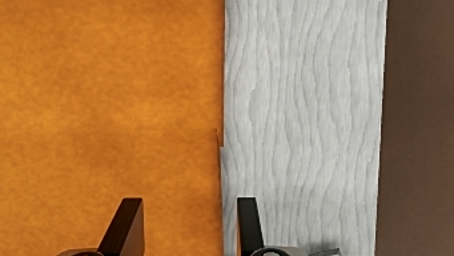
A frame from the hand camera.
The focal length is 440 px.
The distance separating the surface at x=368, y=192 from the fingertips is 0.08 m.
